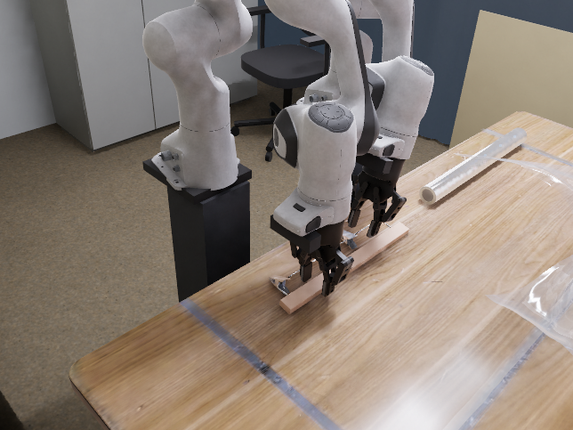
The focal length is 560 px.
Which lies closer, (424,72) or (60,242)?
(424,72)

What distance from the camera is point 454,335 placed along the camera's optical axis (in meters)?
0.960

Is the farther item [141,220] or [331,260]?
[141,220]

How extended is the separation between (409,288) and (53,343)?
4.895 ft

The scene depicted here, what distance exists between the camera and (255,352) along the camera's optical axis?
0.917 metres

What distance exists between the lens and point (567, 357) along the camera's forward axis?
36.52 inches

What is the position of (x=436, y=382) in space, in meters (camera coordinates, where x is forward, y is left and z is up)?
(0.879, -0.234, -0.260)

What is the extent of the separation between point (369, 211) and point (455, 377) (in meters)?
0.458

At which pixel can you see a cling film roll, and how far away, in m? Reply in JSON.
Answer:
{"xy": [428, 193], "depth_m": 1.299}

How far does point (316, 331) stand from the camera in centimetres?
95.7

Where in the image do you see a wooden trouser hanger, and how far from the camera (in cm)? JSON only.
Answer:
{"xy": [300, 296], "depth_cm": 100.5}

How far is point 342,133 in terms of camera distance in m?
0.816

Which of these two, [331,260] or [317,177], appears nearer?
[317,177]

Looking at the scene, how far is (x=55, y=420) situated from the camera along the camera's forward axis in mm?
1789

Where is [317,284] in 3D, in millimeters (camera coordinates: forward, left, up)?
(1032, -56, -127)

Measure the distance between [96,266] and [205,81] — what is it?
149.3 centimetres

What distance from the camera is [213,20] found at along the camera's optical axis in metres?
1.094

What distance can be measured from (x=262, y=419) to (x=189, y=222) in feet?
2.048

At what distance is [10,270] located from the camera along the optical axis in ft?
7.720

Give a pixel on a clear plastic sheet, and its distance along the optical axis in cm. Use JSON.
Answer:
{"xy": [553, 306], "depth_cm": 95.3}
